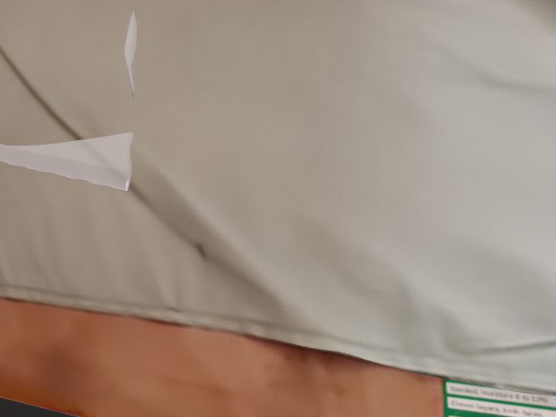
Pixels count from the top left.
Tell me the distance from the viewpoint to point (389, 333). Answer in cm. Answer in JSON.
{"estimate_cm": 38.0}
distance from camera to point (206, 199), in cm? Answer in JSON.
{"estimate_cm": 41.1}
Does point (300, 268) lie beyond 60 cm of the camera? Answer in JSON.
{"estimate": false}
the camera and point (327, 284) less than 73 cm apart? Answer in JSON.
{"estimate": true}
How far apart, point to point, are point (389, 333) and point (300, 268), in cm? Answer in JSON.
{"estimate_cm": 4.8}
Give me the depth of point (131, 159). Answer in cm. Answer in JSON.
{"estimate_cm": 42.8}
